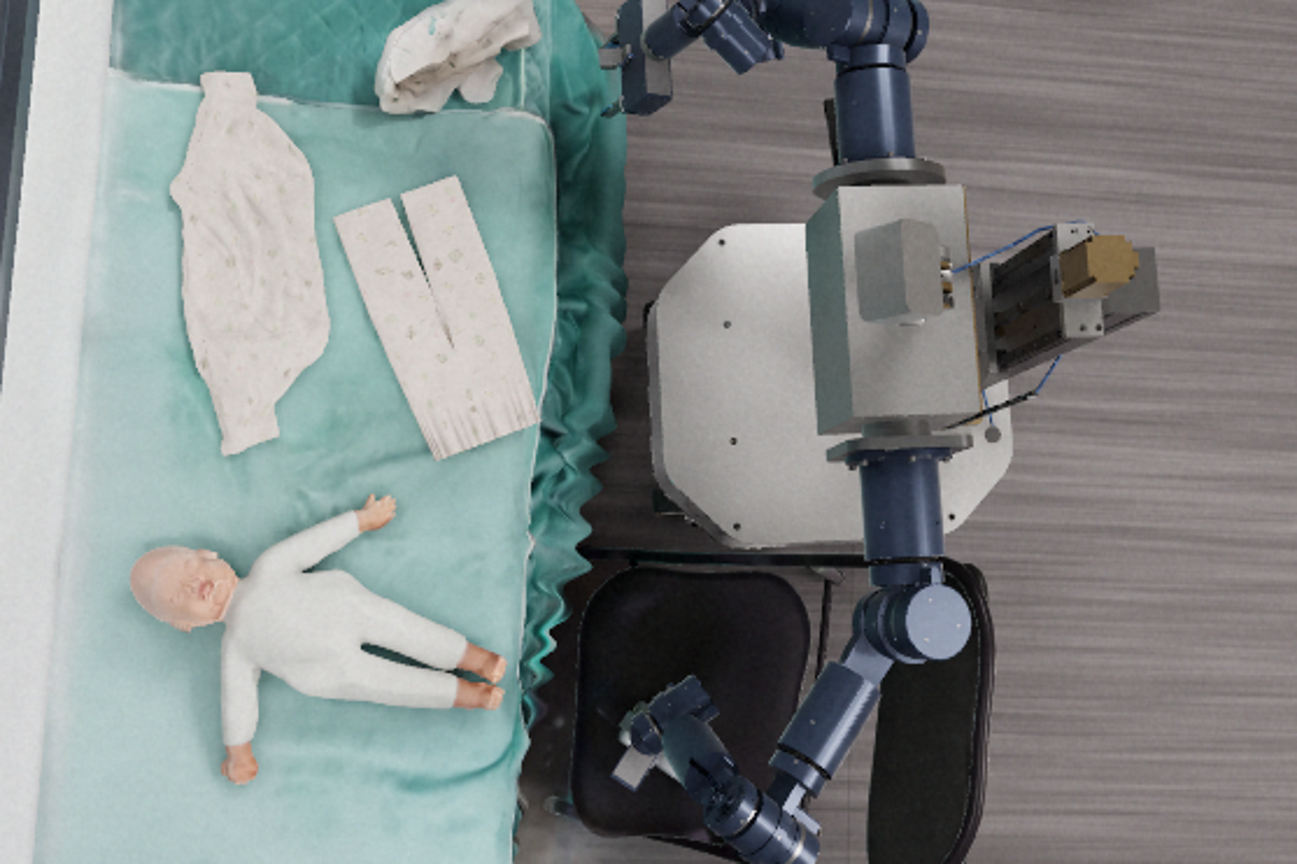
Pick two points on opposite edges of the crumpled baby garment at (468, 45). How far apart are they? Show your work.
Physical size ≈ 25.6 cm
Endpoints: (377, 63), (540, 32)
Size in pixels = √((540 − 377)² + (63 − 32)²) = 166 px
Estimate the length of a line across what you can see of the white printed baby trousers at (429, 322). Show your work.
Physical size ≈ 18.2 cm
Endpoints: (382, 340), (500, 296)
Size in pixels = √((500 − 382)² + (340 − 296)²) = 126 px
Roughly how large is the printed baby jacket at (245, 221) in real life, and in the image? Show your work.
Physical size ≈ 53.8 cm
Endpoints: (228, 72), (271, 437)
Size in pixels = √((271 − 228)² + (437 − 72)²) = 368 px
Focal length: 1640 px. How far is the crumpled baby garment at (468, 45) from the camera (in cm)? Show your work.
Depth = focal length × physical size ÷ size in pixels = 1640 × 25.6 ÷ 166 = 252.9 cm
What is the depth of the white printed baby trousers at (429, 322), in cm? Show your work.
Depth = focal length × physical size ÷ size in pixels = 1640 × 18.2 ÷ 126 = 236.9 cm
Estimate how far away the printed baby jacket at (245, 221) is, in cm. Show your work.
Depth = focal length × physical size ÷ size in pixels = 1640 × 53.8 ÷ 368 = 239.8 cm
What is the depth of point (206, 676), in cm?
226.0
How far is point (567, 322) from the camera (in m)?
2.531
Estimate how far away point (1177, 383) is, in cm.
325.2
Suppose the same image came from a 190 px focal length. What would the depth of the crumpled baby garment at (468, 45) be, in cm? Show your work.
Depth = focal length × physical size ÷ size in pixels = 190 × 25.6 ÷ 166 = 29.3 cm
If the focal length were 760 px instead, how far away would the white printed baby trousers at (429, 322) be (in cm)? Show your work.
Depth = focal length × physical size ÷ size in pixels = 760 × 18.2 ÷ 126 = 109.8 cm
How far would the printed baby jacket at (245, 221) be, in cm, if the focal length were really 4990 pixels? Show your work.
Depth = focal length × physical size ÷ size in pixels = 4990 × 53.8 ÷ 368 = 729.5 cm
